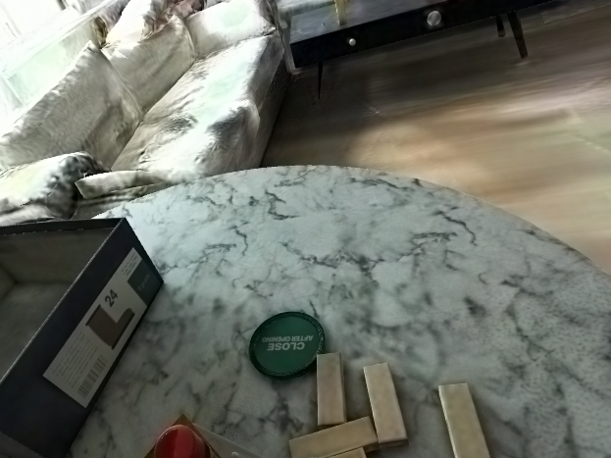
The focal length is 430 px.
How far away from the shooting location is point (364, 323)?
472 mm

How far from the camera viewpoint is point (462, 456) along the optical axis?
0.335 meters

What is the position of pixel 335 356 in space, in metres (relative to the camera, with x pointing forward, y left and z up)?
(0.430, -0.029, -0.130)

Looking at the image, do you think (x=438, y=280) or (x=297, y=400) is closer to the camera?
(x=297, y=400)

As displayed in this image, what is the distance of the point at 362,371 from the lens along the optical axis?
427 mm

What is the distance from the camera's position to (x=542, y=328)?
1.388ft

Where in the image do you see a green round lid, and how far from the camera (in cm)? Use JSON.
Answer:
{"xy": [281, 343], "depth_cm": 46.9}

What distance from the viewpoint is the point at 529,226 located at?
528mm

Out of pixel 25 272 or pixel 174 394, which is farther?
pixel 25 272

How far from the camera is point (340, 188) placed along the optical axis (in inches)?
26.58

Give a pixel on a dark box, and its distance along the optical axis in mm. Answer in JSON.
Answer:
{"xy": [15, 304], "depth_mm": 639}

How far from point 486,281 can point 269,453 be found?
28.9 cm

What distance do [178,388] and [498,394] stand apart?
320mm

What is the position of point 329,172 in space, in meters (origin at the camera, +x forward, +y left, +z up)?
(0.718, -0.035, 0.089)

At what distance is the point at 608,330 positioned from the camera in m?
0.407

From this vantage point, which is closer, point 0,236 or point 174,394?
point 174,394

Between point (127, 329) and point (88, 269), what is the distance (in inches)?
3.85

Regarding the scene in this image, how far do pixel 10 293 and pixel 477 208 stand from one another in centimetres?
71.9

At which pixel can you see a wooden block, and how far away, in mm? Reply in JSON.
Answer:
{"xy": [349, 435], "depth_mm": 365}

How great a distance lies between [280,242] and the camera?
61.0cm
